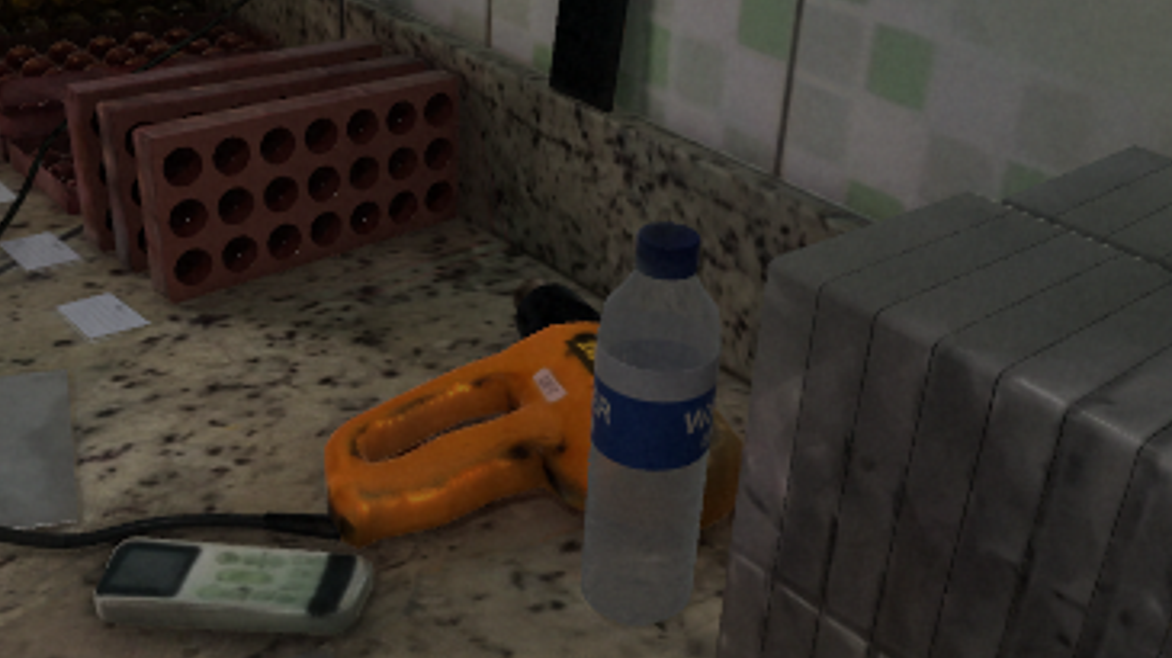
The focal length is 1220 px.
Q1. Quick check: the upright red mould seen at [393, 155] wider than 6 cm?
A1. Yes.

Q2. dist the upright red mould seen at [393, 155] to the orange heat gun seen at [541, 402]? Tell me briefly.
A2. Roughly 38.2 cm in a straight line.

